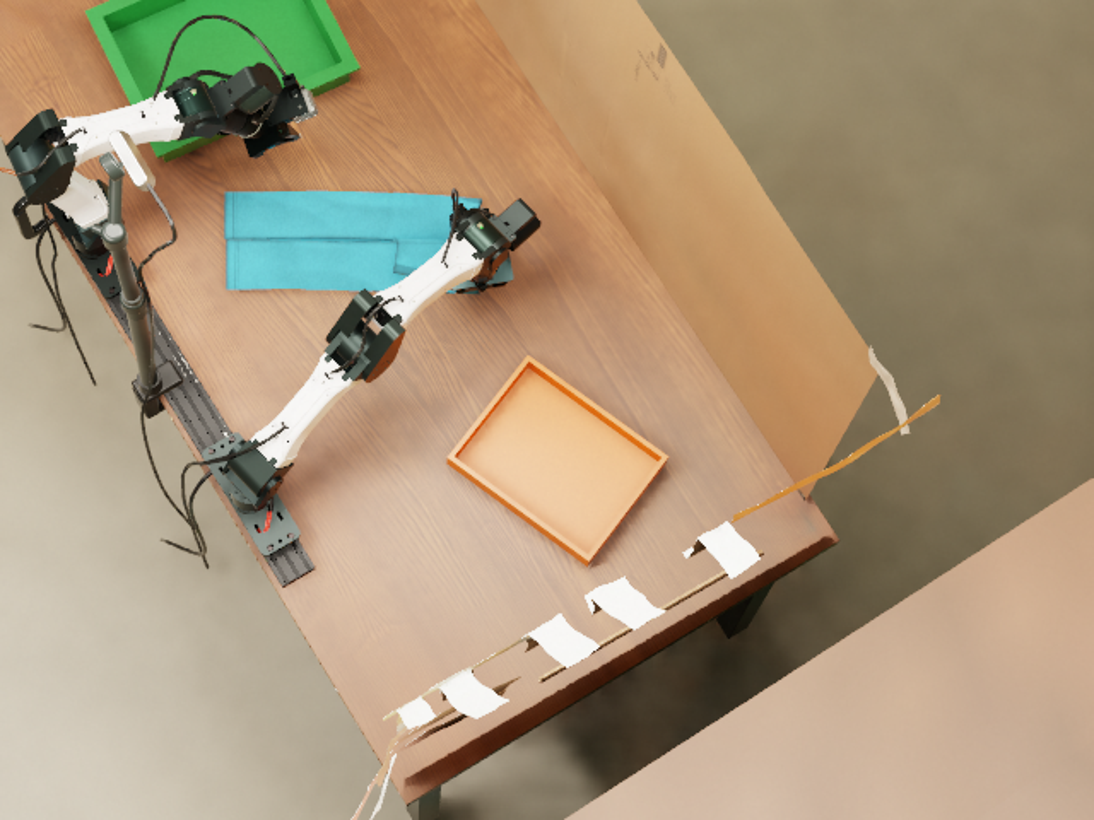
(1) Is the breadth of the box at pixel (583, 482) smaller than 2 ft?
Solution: Yes
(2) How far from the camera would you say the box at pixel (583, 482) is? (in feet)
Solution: 14.4 ft
